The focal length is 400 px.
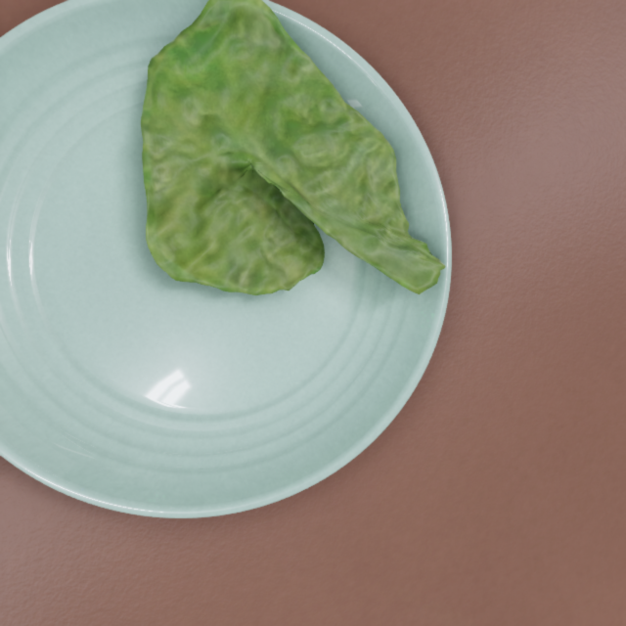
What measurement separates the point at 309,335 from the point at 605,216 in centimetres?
16.6

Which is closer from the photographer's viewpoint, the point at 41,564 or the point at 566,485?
the point at 41,564

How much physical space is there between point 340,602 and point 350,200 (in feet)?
0.59

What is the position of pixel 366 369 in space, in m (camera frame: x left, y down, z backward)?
(-0.023, 0.024, -0.174)

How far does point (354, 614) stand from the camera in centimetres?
18.5

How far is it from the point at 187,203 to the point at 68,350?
76 mm

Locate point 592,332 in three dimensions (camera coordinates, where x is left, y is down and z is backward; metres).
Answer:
(-0.143, 0.010, -0.205)

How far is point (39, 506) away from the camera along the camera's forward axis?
16.5 centimetres

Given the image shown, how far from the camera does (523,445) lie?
19.9 centimetres

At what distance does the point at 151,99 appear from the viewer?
152 millimetres

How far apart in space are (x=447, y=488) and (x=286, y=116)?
0.597 feet

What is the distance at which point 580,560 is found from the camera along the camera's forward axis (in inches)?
7.84

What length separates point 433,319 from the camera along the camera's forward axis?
0.16 metres

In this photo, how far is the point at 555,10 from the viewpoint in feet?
0.66

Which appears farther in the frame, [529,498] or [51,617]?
[529,498]

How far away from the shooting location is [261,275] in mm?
164

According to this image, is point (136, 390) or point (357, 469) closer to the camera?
point (136, 390)
